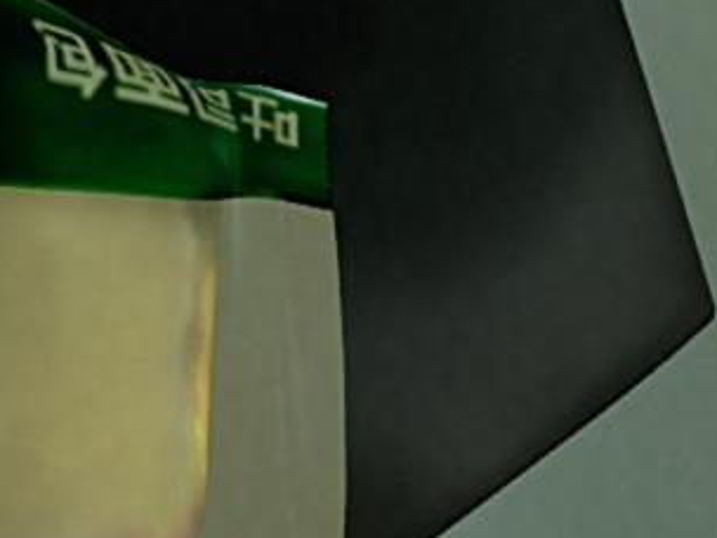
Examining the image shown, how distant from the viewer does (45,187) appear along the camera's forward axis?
0.18 meters

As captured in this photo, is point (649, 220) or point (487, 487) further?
point (649, 220)

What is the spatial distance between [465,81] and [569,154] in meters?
0.05

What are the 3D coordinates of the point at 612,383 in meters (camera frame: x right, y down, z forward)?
(0.098, 0.044, 0.426)

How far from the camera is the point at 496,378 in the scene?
1.311ft

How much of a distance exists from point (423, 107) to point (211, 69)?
7.9cm

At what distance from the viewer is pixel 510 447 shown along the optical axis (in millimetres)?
402

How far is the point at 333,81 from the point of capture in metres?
0.37

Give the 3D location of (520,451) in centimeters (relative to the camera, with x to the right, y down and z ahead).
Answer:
(5.9, 6.7, 40.4)

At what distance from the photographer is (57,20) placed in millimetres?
193

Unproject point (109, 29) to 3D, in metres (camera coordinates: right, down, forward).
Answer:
(-0.075, -0.072, 0.334)

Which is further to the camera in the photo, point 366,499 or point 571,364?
point 571,364

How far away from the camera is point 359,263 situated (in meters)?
0.37

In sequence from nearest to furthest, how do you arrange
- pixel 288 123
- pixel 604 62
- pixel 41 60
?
pixel 41 60, pixel 288 123, pixel 604 62

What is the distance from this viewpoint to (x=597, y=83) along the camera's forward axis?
426 mm

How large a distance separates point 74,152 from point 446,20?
0.776 feet

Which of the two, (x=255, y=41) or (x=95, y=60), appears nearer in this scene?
(x=95, y=60)

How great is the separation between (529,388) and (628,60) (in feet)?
0.44

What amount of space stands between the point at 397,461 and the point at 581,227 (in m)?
0.12

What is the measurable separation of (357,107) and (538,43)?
0.270 ft

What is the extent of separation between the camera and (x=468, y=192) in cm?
39.6

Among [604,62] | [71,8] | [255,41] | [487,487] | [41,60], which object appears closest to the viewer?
[41,60]

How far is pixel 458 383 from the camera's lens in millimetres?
392
